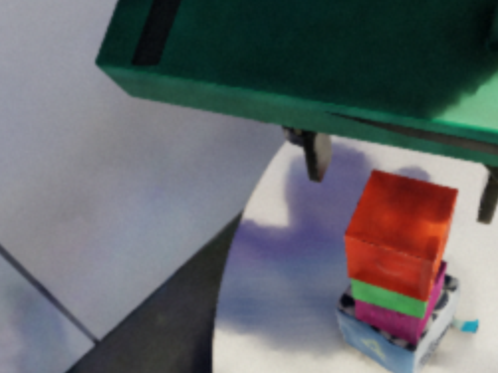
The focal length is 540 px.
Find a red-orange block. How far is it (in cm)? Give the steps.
Location: (393, 254)
Edges: (380, 287), (414, 178)
Size in the image = √((414 - 380)² + (287 - 178)²) = 114 px
Real size ≈ 7.4 cm
Depth = focal length · real size / size in the image = 540 · 7.4 / 114 = 35.1 cm
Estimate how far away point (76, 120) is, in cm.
102.1
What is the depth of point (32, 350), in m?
1.251
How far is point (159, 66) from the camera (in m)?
0.132
